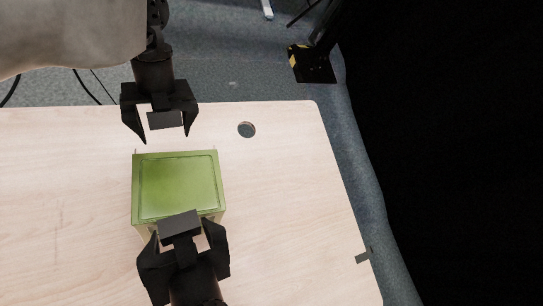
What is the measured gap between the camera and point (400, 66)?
53.39 inches

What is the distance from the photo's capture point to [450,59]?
113.3cm

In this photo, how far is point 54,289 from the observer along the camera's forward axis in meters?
0.388

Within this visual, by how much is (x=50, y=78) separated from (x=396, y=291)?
205.9 centimetres

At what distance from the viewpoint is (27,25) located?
14.3cm

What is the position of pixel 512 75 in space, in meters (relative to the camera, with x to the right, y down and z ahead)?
(0.976, -0.314, 0.934)

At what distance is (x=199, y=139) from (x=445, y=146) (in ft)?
3.880

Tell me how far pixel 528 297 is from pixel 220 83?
1.750 m

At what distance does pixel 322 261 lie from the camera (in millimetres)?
563

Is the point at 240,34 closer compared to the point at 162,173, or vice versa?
the point at 162,173

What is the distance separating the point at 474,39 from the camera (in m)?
1.033

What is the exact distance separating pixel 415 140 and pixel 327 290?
1075 mm

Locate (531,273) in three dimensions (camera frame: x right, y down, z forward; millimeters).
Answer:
(1036, 478, 919)

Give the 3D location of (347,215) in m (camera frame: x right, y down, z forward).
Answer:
(0.208, 0.171, 0.631)

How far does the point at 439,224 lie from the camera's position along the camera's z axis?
1171mm

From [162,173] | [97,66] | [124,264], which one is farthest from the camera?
[124,264]

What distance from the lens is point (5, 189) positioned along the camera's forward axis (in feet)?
1.350

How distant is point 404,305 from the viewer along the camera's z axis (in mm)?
1270

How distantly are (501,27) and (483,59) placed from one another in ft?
0.474

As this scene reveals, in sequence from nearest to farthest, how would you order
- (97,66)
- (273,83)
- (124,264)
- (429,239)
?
(97,66) < (124,264) < (429,239) < (273,83)

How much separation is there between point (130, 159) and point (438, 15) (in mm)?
1516

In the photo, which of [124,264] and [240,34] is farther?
[240,34]
